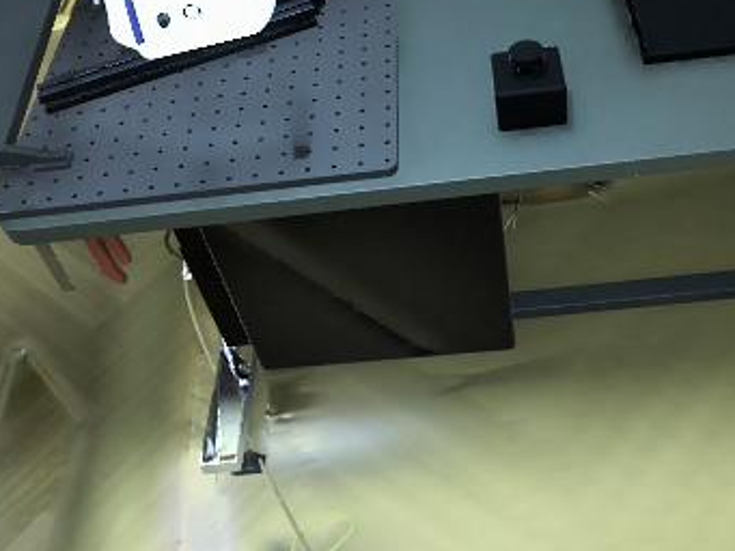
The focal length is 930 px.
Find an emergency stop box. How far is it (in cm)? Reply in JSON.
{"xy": [524, 100], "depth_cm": 101.9}
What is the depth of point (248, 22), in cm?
118.4
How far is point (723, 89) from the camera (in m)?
1.061
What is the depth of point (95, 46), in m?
1.263
